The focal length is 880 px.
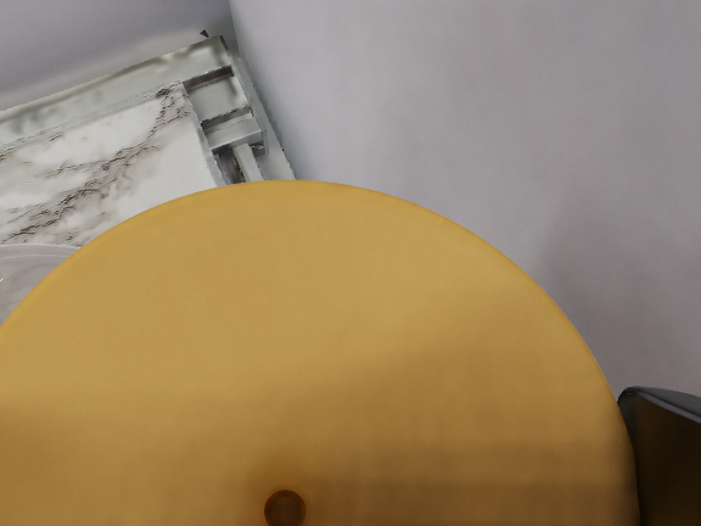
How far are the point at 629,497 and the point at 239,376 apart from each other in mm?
44

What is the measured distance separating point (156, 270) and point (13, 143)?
1.400ft

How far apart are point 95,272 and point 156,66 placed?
443 millimetres

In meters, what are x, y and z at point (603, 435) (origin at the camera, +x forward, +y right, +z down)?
(0.096, 0.027, 0.019)

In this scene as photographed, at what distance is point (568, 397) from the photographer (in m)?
0.097

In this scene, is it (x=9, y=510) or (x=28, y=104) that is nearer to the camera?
(x=9, y=510)

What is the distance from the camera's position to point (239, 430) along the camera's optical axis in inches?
3.88

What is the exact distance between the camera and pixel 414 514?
96 mm

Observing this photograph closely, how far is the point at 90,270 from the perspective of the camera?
10.1 cm

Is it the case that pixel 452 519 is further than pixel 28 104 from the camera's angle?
No

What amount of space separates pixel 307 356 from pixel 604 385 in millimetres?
33

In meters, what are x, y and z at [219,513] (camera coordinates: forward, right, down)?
(0.096, -0.014, 0.027)

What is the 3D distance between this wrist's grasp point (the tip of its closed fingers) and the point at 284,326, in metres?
0.008

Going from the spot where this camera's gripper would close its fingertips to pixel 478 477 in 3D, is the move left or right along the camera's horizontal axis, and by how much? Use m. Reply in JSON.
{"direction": "right", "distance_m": 0.021}

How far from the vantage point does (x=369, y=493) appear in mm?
97

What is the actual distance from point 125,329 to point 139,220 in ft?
0.042

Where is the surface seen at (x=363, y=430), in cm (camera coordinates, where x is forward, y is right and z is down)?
(9.9, 0.1, 1.9)

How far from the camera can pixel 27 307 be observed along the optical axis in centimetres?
9.9

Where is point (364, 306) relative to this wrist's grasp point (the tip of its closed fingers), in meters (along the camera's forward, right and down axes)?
(0.006, 0.009, -0.008)

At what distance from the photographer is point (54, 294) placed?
100 mm

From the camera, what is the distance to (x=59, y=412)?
97 millimetres

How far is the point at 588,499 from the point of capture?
0.309 feet

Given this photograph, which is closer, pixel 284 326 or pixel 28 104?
pixel 284 326

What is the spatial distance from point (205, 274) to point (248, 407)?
0.053 ft
